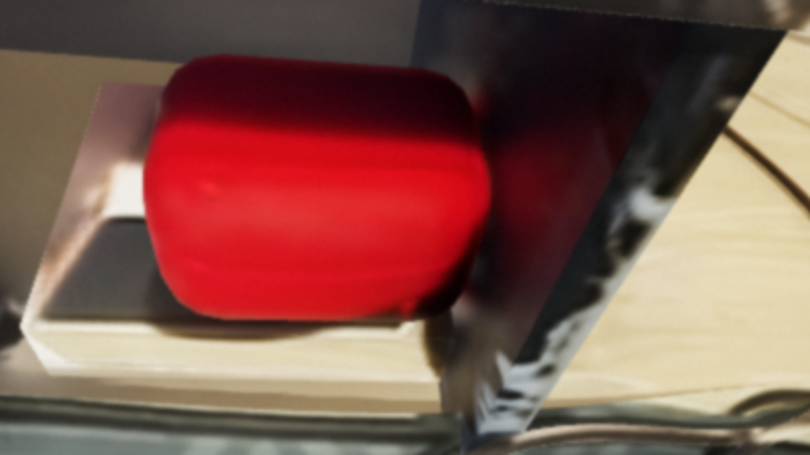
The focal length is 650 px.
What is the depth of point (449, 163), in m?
0.112
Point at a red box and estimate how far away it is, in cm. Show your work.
Position in the image: (360, 146)
Edges: (143, 185), (487, 191)
Span in pixels = √((487 − 143)² + (191 − 185)²) = 344 px
Physical span ≈ 5.8 cm
Depth = focal length × physical span / span in pixels = 650 × 5.8 / 344 = 11.0 cm
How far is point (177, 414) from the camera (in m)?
0.124
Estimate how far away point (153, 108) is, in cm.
17.2
